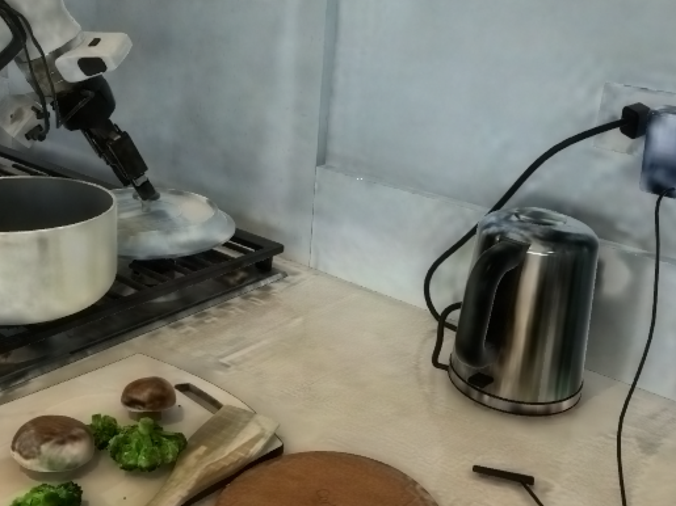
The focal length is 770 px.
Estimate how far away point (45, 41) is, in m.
0.89
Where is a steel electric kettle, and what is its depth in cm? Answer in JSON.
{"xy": [520, 283], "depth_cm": 75.0}
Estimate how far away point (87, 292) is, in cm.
79.7
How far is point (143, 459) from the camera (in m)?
0.63
